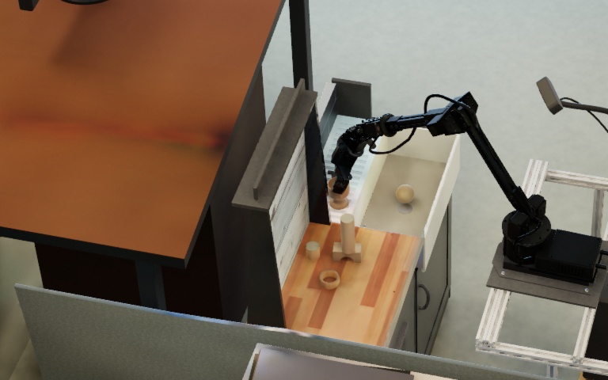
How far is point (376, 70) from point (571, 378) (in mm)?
1206

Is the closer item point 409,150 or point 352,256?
point 352,256

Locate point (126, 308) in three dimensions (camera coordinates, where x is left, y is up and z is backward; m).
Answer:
(0.348, -0.232, -4.107)

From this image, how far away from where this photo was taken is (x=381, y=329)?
4268mm

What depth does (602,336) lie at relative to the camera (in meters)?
4.520

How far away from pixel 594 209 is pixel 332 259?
594 millimetres

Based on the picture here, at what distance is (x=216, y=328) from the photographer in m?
4.077

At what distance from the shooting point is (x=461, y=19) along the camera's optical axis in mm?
5837

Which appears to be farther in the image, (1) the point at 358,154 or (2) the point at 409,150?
(2) the point at 409,150

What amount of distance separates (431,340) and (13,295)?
104.4 centimetres

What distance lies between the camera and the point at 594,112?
5.531 meters

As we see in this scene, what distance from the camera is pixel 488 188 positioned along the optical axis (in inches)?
210.21

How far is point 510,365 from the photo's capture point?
192.94 inches

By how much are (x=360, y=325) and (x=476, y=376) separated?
38.8 cm

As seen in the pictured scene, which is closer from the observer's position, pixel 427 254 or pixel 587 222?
pixel 427 254

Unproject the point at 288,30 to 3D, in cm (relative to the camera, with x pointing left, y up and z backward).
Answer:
(4.3, 44.4, -583.4)

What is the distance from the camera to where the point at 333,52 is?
5755mm

